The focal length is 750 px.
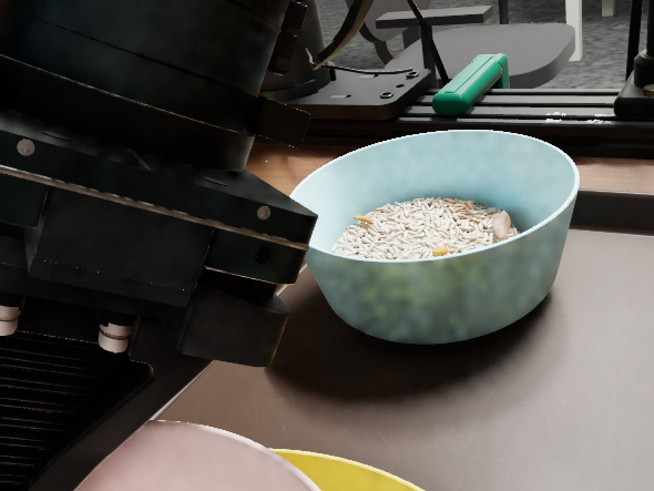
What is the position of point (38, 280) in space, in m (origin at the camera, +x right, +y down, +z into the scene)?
(-0.054, 0.007, 0.140)

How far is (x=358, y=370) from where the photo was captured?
0.287 metres

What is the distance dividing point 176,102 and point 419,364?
174 millimetres

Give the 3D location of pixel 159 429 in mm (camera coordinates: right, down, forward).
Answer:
(-40, 44, 179)

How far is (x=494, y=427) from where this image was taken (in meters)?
0.247

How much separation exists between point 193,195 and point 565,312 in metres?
0.212

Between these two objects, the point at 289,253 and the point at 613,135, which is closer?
the point at 289,253

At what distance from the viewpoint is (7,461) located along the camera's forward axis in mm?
166

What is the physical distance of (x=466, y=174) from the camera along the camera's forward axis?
355 mm

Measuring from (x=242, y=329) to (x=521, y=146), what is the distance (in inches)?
9.08

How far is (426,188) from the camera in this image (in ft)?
1.190

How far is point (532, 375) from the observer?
266 millimetres

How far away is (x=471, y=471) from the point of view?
232mm

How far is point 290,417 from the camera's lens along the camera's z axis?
271 millimetres

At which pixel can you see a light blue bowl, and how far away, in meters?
(366, 288), 0.273 meters

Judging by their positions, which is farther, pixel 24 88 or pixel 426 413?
pixel 426 413

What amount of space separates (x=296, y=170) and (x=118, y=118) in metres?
0.355

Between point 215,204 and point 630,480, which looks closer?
point 215,204
